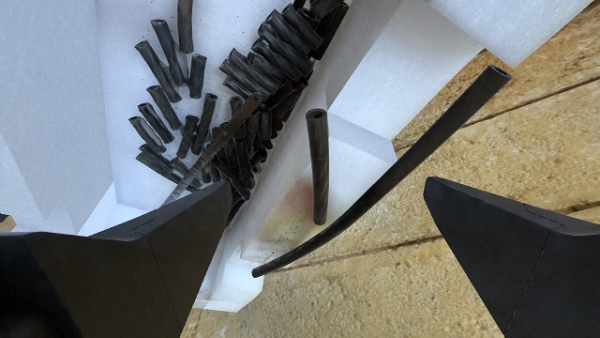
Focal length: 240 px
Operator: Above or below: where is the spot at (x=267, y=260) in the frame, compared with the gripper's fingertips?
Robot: Below
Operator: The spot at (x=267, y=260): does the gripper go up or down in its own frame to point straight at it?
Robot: Down
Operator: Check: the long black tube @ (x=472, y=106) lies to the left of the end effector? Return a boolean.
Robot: False
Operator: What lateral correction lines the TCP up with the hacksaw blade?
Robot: 6.5 cm left
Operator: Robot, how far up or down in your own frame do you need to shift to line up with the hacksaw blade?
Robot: 1.1 cm up
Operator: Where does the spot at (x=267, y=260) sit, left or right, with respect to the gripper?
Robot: Left
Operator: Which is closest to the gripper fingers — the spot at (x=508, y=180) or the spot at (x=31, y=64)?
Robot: The spot at (x=31, y=64)
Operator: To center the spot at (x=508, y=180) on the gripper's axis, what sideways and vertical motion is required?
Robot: 30.8 cm right and 11.7 cm down
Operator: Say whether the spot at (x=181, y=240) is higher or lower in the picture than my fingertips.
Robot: Lower
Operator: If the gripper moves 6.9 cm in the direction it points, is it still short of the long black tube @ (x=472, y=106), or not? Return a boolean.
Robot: False
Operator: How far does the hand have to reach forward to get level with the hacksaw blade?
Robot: 15.0 cm
